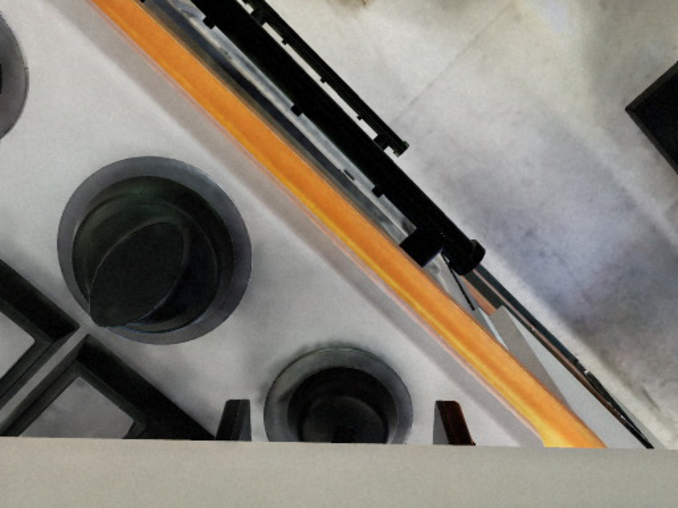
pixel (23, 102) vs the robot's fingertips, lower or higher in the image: Higher.
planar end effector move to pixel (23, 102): Left 9.2 centimetres and up 9.9 centimetres.
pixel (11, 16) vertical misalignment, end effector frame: Up 12.2 centimetres.
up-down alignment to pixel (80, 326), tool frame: Up 2.9 centimetres.
